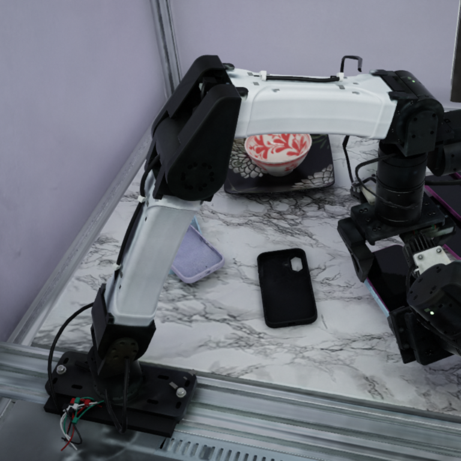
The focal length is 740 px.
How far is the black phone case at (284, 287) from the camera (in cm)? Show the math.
True size ≈ 7.6 cm
Edge pixels: (261, 291), (312, 284)
Size in the image = √((312 - 261)² + (291 - 284)²) = 51 px
Depth = focal length × true size / size in the image = 740 × 7.6 / 51 = 110.3 cm
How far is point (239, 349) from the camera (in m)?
1.03
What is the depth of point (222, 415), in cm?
95.5
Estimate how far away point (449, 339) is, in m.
0.76
